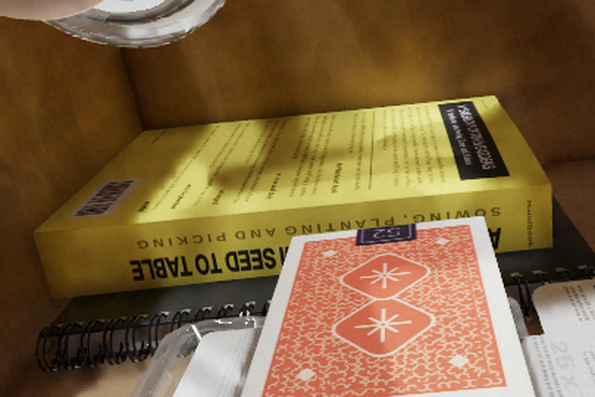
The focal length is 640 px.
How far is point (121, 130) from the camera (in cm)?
35.3
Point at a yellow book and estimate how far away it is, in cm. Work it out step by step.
Pixel: (212, 202)
Edge pixels: (47, 220), (541, 169)
Span in pixels = √((541 - 47)² + (220 - 169)²) = 497 px
Physical span ≈ 20.6 cm
Distance from the camera = focal length · physical span / span in pixels = 640 · 20.6 / 497 = 26.5 cm
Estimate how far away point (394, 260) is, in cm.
19.4
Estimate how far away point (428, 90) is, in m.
0.371
